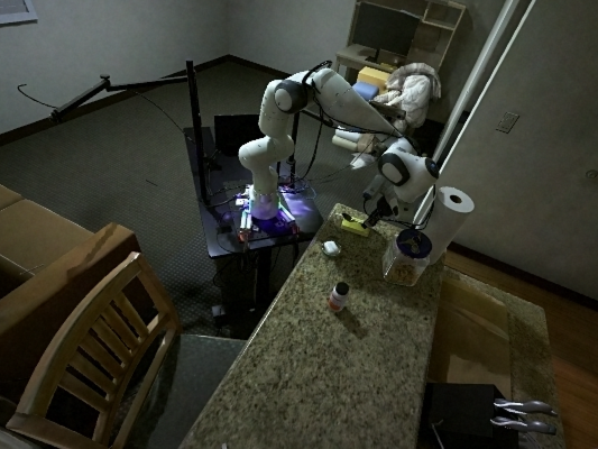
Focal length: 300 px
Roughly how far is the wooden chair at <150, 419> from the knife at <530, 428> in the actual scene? 1053 millimetres.
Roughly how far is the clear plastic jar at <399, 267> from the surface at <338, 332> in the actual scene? 299 millimetres.
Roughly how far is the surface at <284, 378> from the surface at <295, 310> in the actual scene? 204 millimetres.
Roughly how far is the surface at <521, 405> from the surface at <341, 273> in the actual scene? 588 millimetres.
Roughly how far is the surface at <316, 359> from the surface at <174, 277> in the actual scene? 1530 millimetres.
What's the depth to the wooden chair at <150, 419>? 991 millimetres.
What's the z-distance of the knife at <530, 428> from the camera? 631 millimetres.
